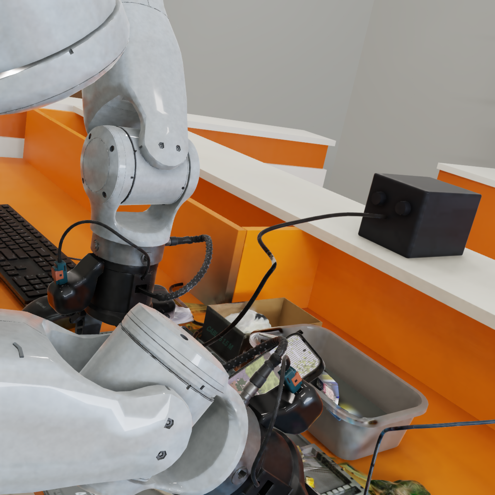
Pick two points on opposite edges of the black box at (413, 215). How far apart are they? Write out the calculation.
Real size ≈ 18.0 cm
Edge pixels: (367, 200), (469, 234)
Size in the image = √((469 − 367)² + (234 − 200)²) = 108 px
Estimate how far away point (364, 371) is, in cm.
81.0
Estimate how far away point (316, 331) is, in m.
0.875
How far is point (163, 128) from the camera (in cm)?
57.1
